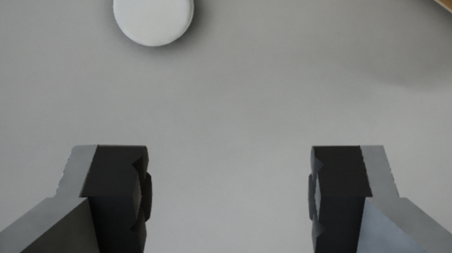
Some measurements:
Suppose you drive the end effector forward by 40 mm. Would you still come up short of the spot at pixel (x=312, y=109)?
Yes
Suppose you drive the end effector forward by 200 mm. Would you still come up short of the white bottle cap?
No
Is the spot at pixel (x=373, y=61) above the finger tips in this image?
Yes
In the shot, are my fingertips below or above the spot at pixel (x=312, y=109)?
Below
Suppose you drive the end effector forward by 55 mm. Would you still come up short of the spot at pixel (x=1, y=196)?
Yes
